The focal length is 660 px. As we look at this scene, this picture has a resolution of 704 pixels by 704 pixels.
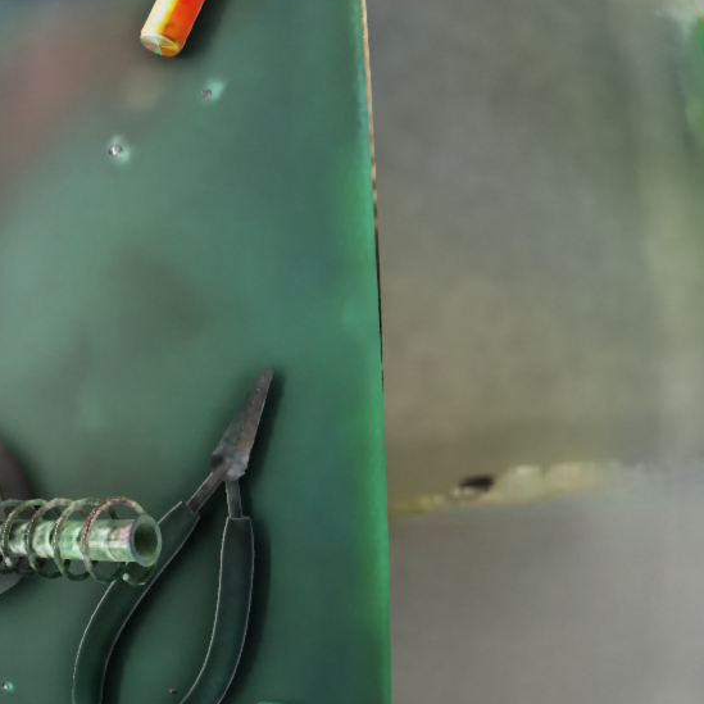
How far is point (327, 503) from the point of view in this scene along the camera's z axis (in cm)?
22.4

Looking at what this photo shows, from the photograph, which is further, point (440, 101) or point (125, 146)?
point (440, 101)

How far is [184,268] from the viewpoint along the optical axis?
8.89 inches

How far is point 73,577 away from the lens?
13.8cm

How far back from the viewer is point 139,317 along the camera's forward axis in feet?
0.735

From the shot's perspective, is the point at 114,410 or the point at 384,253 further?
the point at 384,253

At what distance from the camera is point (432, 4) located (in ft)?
3.293

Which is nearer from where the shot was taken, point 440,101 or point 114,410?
point 114,410

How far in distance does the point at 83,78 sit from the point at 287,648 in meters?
0.228

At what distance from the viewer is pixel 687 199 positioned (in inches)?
39.60

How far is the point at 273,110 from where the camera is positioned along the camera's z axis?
0.231 m

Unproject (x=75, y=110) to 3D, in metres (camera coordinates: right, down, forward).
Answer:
(-0.106, -0.093, 0.227)

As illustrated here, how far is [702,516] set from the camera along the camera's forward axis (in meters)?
0.973

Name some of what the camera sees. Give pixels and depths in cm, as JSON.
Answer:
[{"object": "yellow stick", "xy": [164, 19], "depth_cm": 21.4}]

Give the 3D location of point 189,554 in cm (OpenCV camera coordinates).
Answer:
(-5.6, 7.1, 22.0)

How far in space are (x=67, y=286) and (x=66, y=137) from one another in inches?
2.31

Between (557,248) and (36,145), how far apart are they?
2.895 feet

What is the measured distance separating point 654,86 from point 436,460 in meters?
0.746
